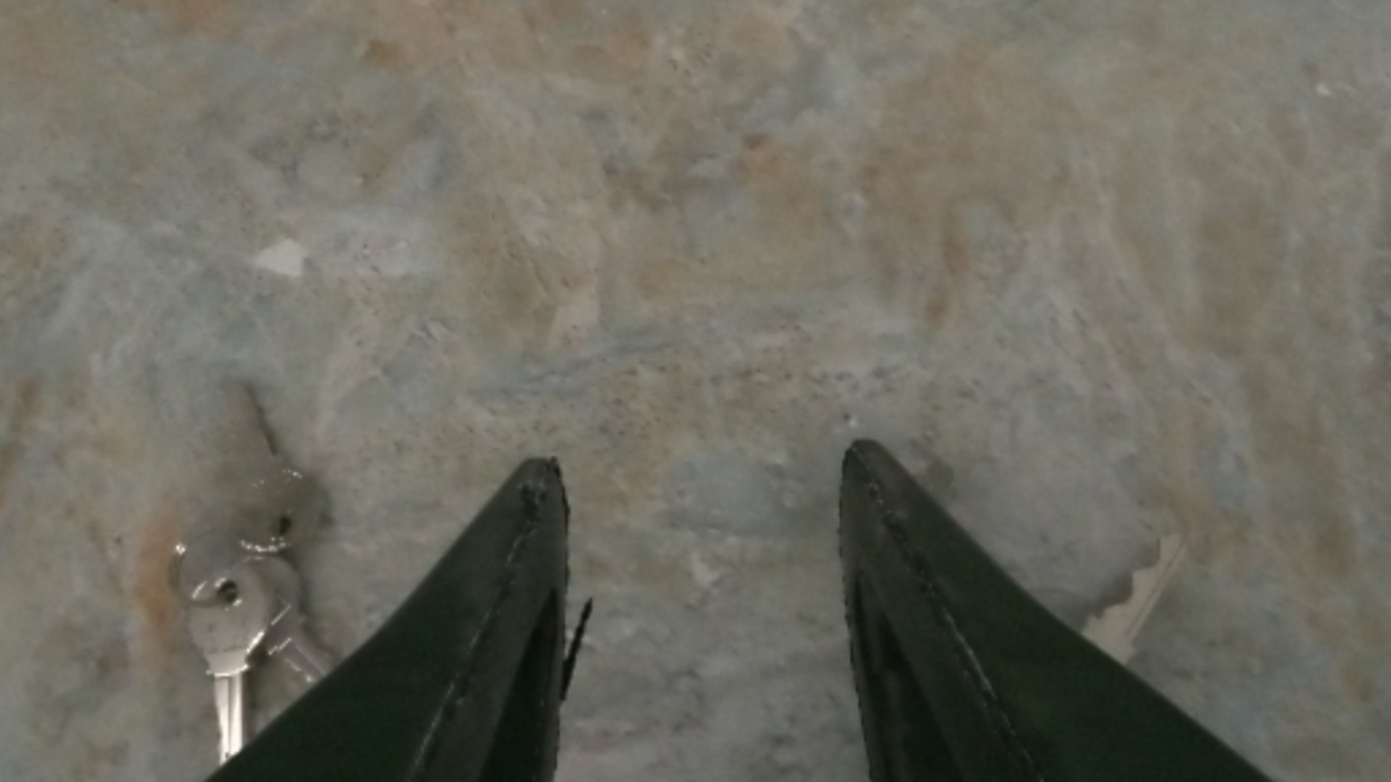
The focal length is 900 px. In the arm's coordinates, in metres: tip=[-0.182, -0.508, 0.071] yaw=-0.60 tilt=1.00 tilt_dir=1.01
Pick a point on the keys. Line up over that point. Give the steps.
Keys: pixel (254, 623)
Spot straight below the gripper: (726, 562)
Offset right in the image ≈ -0.084 m
Offset up in the image ≈ -0.007 m
Image right, in the arm's axes = (cos(yaw), sin(yaw)) = (cos(-0.60), sin(-0.60)) = (0.825, -0.565)
Image up, in the arm's axes = (-sin(yaw), cos(yaw)) = (0.565, 0.825)
Move = offset right × image right + offset up × image up = -0.084 × (0.825, -0.565) + (-0.007) × (0.565, 0.825) = (-0.073, 0.042) m
Target = tip + move = (-0.182, -0.508) + (-0.073, 0.042) = (-0.255, -0.466) m
Length of the move = √((-0.073)² + 0.042²) = 0.084 m
Lined up before moving (within 0.02 m)? 0.084 ≥ 0.02, so no
